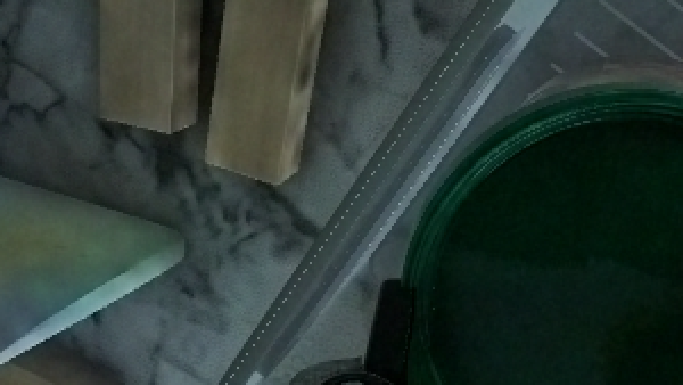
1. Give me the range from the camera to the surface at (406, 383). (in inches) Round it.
~5 inches
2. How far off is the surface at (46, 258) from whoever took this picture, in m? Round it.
~0.25 metres
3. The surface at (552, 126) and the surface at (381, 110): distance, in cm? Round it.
~11 centimetres
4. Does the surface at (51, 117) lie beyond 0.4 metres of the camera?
No
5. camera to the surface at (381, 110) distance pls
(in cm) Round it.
~24 centimetres
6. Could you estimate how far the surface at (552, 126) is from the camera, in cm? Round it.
~14 centimetres
